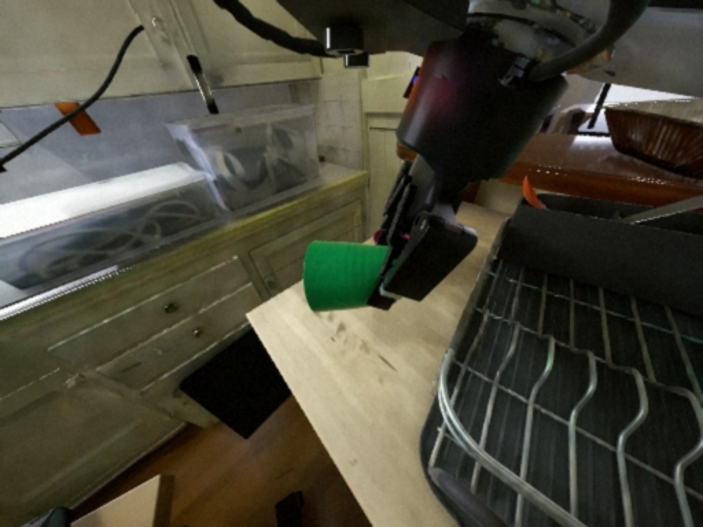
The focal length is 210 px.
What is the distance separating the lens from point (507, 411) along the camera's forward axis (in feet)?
0.718

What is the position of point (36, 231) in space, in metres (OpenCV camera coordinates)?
(-0.698, -0.071, 0.461)

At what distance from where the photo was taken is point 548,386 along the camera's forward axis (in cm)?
23.3

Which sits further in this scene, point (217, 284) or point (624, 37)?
point (217, 284)

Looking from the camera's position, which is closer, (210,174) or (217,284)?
(210,174)

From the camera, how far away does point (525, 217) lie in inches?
11.60

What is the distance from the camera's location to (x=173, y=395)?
77.0 cm

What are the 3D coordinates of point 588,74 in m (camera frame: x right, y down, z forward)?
(0.124, -0.099, 0.109)

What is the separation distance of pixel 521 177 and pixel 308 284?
1.529 ft

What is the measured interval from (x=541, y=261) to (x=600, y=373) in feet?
0.501

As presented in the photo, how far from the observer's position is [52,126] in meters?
0.224

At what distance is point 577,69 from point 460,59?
6.8 cm

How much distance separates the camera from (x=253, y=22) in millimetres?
152

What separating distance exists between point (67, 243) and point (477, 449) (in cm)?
86.8

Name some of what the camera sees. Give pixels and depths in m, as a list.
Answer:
- long white slab (140, 190): 0.601 m
- flat box (56, 246): 0.495 m
- tall box (256, 146): 0.694 m
- green cup (326, 266): 0.185 m
- kitchen drawer (142, 362): 0.651 m

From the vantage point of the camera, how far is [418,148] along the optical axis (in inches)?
4.53

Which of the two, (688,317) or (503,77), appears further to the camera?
(688,317)

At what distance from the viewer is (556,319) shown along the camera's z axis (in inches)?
11.34
